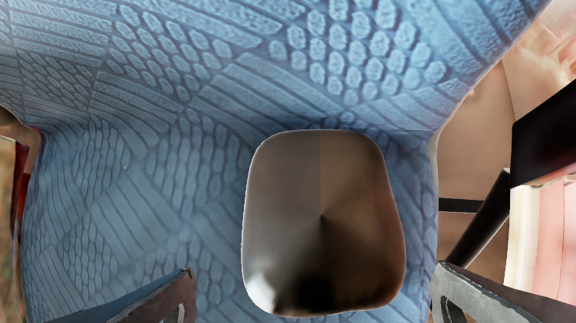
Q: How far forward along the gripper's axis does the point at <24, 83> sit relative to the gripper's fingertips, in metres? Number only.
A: 0.056
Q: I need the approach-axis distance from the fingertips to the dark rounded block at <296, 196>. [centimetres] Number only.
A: 3.8
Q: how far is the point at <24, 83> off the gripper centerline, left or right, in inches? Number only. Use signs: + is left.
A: 7.9
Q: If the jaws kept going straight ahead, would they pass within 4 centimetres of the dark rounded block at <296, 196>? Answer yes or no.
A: yes
